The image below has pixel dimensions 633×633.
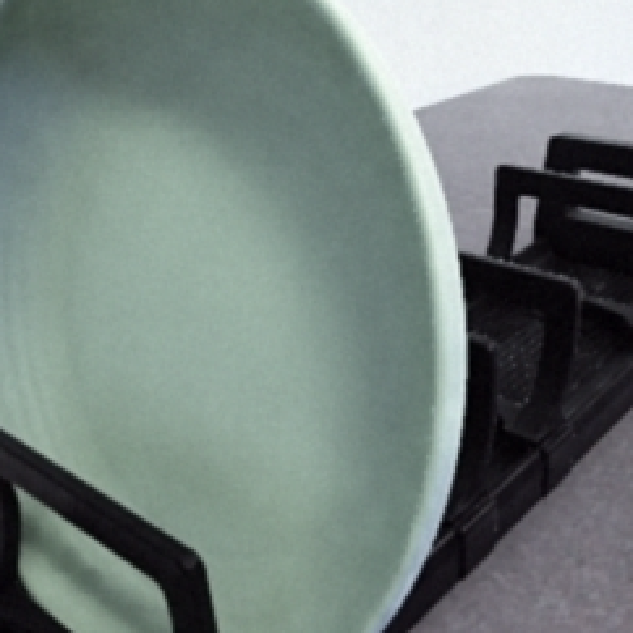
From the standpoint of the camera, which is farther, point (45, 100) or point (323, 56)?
point (45, 100)

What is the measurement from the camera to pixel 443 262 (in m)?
0.153

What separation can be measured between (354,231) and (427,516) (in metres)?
0.071

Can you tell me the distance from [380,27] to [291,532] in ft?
2.220

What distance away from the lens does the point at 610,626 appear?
0.253 metres

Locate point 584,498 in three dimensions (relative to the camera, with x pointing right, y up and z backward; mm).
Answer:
(103, -70, -310)

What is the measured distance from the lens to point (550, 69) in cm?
103.7

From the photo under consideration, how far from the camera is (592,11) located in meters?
1.069

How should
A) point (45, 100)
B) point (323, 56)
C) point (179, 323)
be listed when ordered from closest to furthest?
point (323, 56), point (179, 323), point (45, 100)

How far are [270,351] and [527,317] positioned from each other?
234 mm

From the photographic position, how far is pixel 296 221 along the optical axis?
8.24 inches

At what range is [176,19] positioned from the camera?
0.742 ft

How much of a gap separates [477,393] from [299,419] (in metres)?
0.080

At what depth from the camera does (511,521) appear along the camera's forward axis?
29.5 centimetres

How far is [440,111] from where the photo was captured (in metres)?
0.854

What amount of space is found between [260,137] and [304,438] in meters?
0.076

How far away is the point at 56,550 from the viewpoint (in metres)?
0.271

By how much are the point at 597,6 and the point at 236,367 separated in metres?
1.008

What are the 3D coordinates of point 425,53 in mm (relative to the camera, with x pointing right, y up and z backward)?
(110, 259, -864)

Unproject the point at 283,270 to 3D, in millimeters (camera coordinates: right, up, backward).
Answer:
(-8, 11, -213)

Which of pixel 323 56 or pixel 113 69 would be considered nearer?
pixel 323 56

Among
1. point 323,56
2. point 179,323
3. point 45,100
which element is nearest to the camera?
point 323,56
